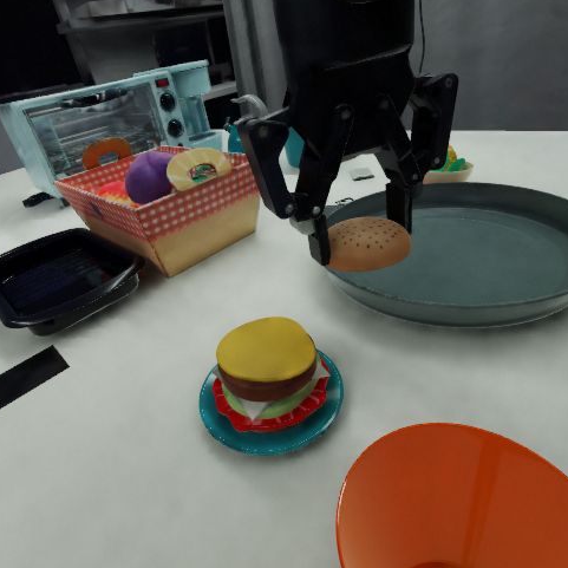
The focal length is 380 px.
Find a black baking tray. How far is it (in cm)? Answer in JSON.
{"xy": [52, 269], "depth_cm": 52.4}
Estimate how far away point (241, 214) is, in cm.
48.6
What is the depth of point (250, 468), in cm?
22.9
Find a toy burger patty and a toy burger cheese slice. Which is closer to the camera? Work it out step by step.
Toy burger patty: at (254, 390), depth ≈ 22.3 cm
Toy burger cheese slice: at (278, 346), depth ≈ 24.6 cm
Comparison: 22.3 < 24.6
Answer: toy burger patty
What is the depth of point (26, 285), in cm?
49.5
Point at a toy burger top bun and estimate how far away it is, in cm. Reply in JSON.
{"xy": [372, 240], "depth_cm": 25.4}
